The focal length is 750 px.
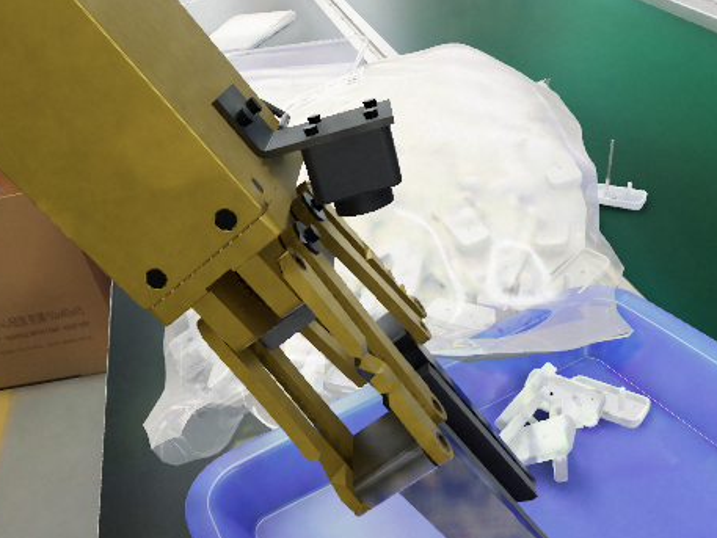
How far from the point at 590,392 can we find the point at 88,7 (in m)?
0.30

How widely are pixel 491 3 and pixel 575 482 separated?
0.84m

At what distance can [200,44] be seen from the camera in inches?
8.87

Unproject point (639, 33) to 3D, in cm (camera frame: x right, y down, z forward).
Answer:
(30.3, -24.8, 86.1)

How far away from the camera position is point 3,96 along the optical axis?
167mm

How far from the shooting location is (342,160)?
20.1cm

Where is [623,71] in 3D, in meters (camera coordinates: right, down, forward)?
(0.262, -0.190, 0.785)

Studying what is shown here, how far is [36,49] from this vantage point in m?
0.16

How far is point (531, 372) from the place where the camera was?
1.303 ft

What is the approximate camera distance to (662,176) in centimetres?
60.2

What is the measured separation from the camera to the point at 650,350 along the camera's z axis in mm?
388

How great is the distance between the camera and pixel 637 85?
0.75 metres

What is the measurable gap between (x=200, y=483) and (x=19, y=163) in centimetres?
22.2

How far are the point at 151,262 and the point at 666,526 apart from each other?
0.841 feet

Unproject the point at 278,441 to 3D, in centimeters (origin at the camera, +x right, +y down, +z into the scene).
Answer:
(-4.0, 8.7, 36.8)

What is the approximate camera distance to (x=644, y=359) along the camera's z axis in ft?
1.28

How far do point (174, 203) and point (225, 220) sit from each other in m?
0.01
